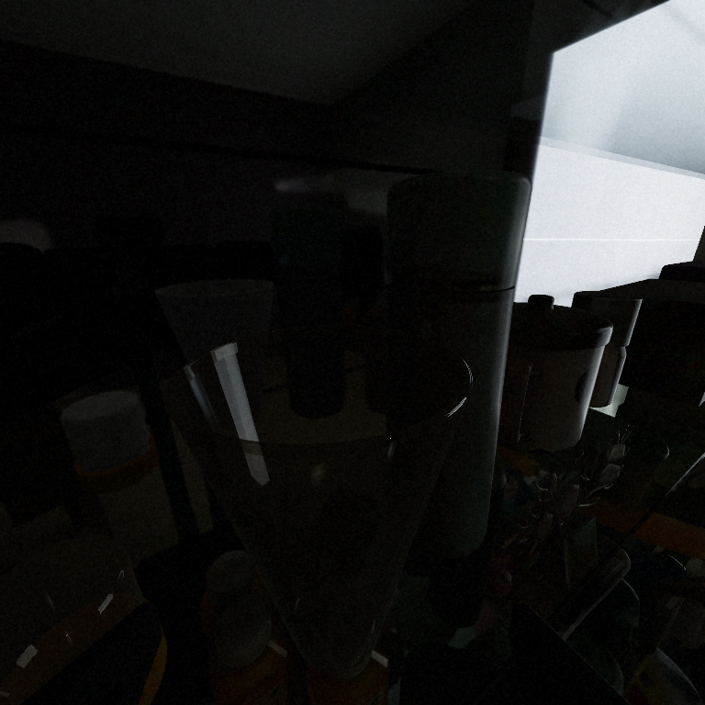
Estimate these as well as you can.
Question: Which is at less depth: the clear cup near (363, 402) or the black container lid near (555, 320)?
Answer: The clear cup.

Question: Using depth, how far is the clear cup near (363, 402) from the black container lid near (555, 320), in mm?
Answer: 182 millimeters.

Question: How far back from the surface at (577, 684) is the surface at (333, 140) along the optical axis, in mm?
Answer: 136 millimeters.

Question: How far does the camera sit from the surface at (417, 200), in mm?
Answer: 129 millimeters.

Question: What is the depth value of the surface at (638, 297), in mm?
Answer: 315 millimeters.

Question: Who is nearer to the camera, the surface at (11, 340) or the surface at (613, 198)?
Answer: The surface at (11, 340).

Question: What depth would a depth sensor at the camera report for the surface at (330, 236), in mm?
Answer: 217 millimeters.

